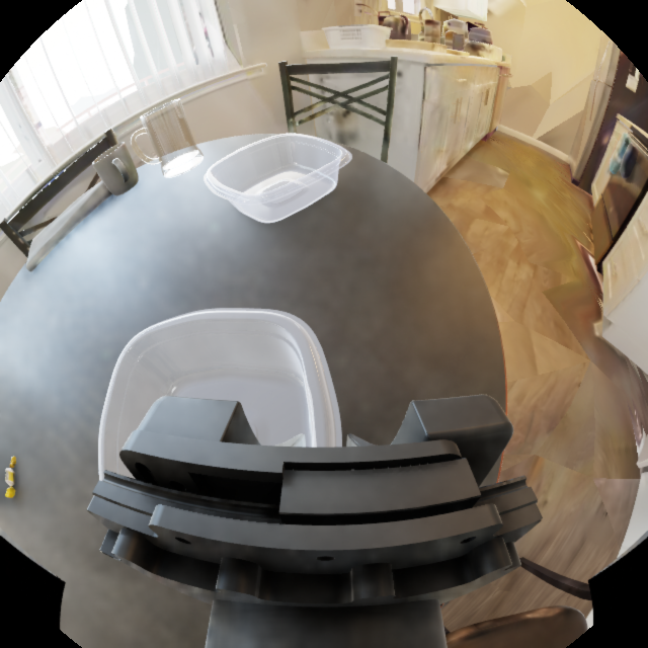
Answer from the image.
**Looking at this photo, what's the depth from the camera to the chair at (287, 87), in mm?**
813 millimetres

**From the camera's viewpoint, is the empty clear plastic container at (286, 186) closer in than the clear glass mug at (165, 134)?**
yep

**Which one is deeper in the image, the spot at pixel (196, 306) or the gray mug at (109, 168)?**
the gray mug at (109, 168)

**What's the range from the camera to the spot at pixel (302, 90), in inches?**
33.6 inches

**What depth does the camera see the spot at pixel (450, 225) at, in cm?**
29.7 centimetres

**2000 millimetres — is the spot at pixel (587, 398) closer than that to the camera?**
yep

